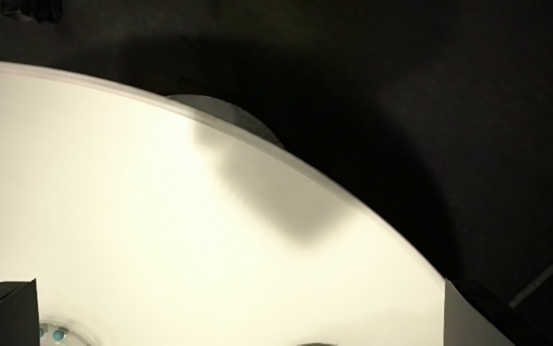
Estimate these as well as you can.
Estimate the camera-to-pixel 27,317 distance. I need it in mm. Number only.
108
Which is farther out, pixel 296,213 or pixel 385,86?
pixel 385,86
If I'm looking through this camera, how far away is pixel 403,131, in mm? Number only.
1441
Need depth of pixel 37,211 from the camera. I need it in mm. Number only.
371
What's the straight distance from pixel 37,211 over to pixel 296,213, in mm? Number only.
178
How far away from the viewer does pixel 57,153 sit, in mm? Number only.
360
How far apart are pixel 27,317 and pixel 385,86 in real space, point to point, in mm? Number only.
1367
